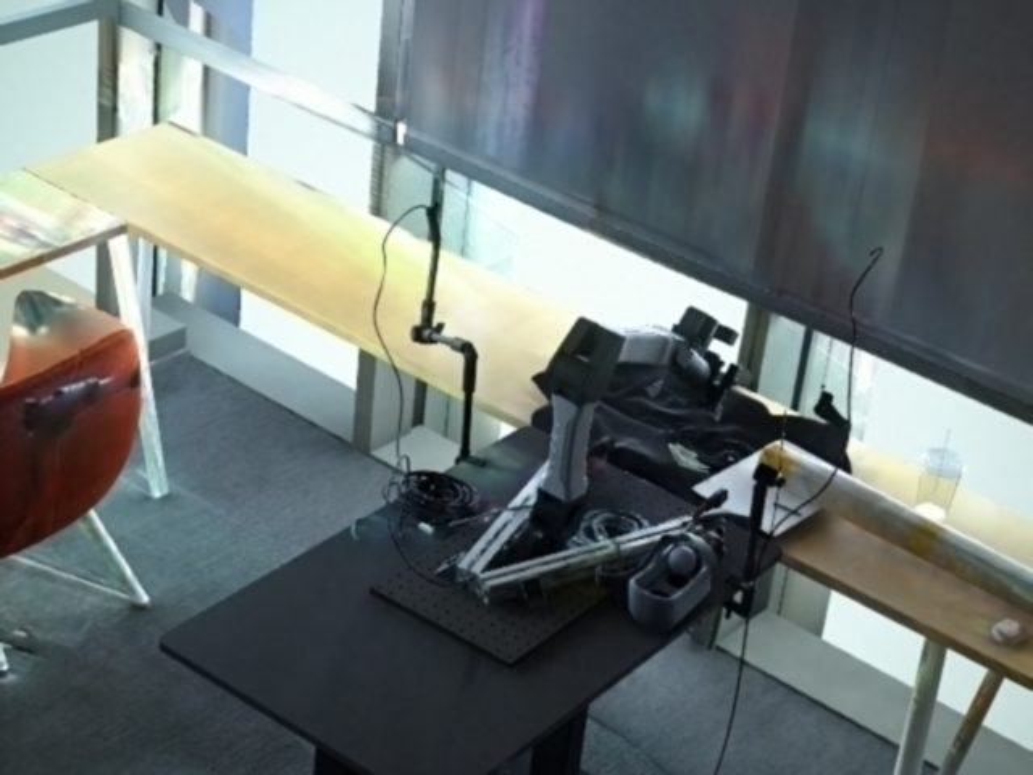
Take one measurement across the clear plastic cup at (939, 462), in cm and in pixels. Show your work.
Actual size ≈ 8.9 cm
Edges: (918, 459), (965, 467)
Size in the image = √((965 - 918)² + (467 - 459)²) = 48 px
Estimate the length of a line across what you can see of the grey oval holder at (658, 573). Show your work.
Actual size ≈ 17.5 cm
Edges: (626, 606), (697, 536)
Size in the image = √((697 - 626)² + (606 - 536)²) = 100 px
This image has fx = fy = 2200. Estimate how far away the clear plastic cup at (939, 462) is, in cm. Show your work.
Distance = focal length · actual size / size in the image = 2200 · 8.9 / 48 = 407.9 cm
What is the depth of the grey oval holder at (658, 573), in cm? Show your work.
Distance = focal length · actual size / size in the image = 2200 · 17.5 / 100 = 385.0 cm
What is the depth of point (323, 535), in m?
5.19
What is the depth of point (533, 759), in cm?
424.1
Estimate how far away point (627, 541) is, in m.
3.87
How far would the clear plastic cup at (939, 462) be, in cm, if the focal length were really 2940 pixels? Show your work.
Distance = focal length · actual size / size in the image = 2940 · 8.9 / 48 = 545.1 cm
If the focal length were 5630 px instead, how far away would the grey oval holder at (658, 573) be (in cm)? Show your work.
Distance = focal length · actual size / size in the image = 5630 · 17.5 / 100 = 985.2 cm
